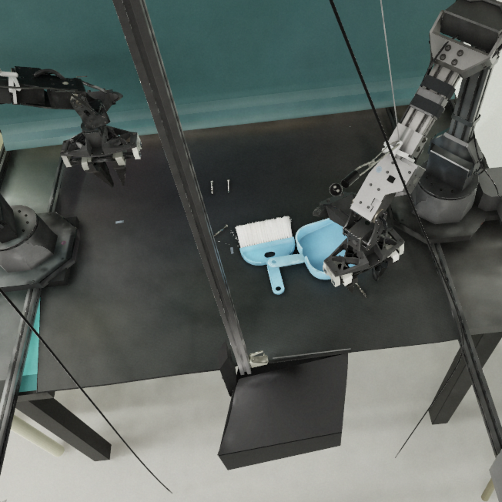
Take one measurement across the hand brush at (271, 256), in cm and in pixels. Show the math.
Physical span ≈ 9.9 cm
Edges: (247, 262), (292, 252)
Span in pixels = √((292 − 247)² + (262 − 252)²) = 46 px
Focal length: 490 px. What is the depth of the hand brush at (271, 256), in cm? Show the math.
Depth = focal length × physical span / span in pixels = 490 × 9.9 / 46 = 105.5 cm
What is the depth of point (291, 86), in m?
1.270
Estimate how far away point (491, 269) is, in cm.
102.2
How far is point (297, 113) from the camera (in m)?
1.294
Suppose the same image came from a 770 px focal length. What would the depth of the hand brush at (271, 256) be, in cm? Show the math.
Depth = focal length × physical span / span in pixels = 770 × 9.9 / 46 = 165.7 cm
